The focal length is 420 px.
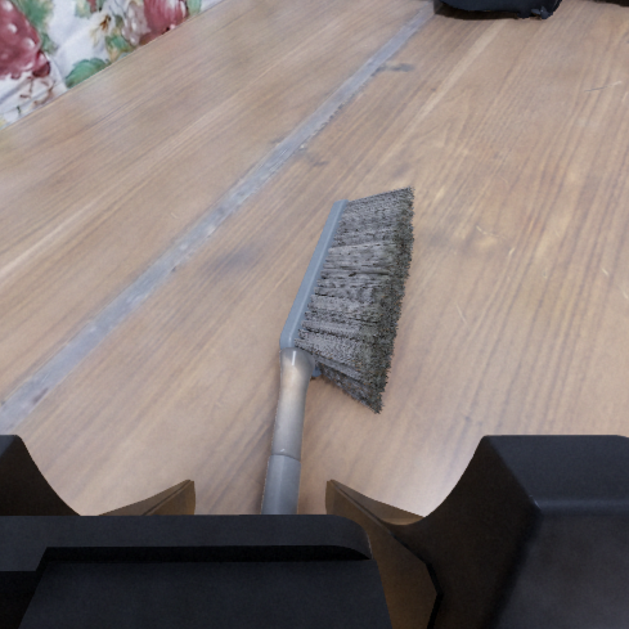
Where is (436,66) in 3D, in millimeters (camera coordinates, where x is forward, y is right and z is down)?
(423, 116, -253)

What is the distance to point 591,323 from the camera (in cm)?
26.1

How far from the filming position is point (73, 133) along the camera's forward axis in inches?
14.52

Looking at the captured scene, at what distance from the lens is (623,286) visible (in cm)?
27.6

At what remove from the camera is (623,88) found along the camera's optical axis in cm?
39.5

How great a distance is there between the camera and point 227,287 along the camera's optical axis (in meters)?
0.272

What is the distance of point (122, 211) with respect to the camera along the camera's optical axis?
31.1 centimetres

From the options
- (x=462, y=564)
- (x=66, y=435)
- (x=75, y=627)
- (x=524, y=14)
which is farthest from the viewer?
(x=524, y=14)

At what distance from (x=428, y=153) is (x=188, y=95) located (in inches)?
9.62

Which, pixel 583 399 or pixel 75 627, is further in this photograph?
pixel 583 399

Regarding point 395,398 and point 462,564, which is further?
point 395,398

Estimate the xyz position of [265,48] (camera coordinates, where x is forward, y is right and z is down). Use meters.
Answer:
(0.453, -0.061, -0.305)

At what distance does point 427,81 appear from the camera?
1.335ft

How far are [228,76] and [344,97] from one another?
0.129m

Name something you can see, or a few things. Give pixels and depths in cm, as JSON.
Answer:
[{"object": "grey brush", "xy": [372, 274], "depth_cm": 23.9}]

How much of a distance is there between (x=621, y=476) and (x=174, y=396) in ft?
0.706

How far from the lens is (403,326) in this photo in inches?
10.18

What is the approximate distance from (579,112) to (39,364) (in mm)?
459
